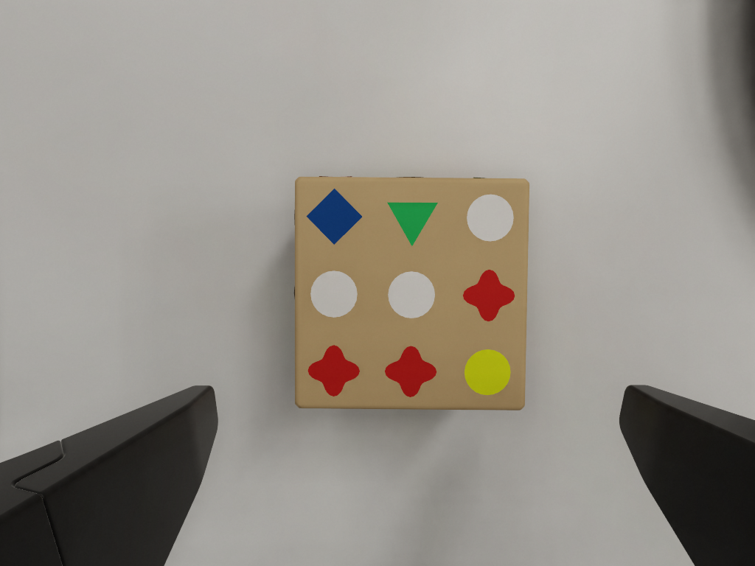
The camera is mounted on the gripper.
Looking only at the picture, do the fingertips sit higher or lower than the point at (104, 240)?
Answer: lower
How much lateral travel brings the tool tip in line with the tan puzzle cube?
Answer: 0.7 cm right
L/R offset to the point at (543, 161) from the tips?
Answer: 4.6 cm right
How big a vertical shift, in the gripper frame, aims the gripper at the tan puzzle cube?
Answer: 1.5 cm up
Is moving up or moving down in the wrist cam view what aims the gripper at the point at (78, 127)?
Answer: up
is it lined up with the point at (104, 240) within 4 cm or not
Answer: no
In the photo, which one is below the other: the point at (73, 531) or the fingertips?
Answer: the point at (73, 531)
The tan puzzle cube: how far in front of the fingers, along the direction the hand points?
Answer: 2.3 cm
